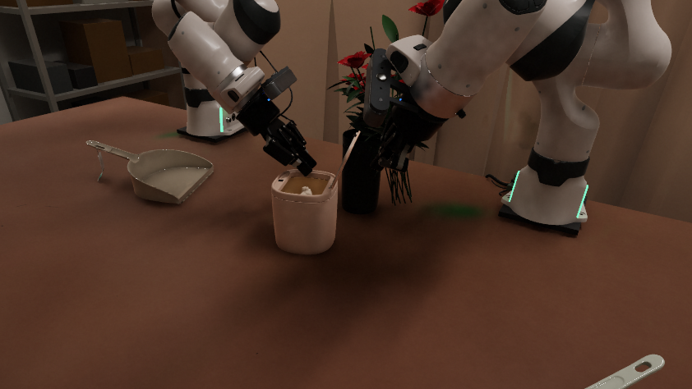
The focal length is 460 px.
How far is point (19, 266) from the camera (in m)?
0.858
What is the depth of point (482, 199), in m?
1.151
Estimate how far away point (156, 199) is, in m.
1.087
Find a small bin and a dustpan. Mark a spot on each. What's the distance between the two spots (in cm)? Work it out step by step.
Small bin: pixel (292, 223), depth: about 87.7 cm
Dustpan: pixel (174, 182), depth: about 118.4 cm
Gap across the image: about 35.9 cm
Depth gap = 118.4 - 87.7 = 30.7 cm
Total distance = sqrt(gap across the image^2 + depth gap^2) = sqrt(35.9^2 + 30.7^2) = 47.2 cm
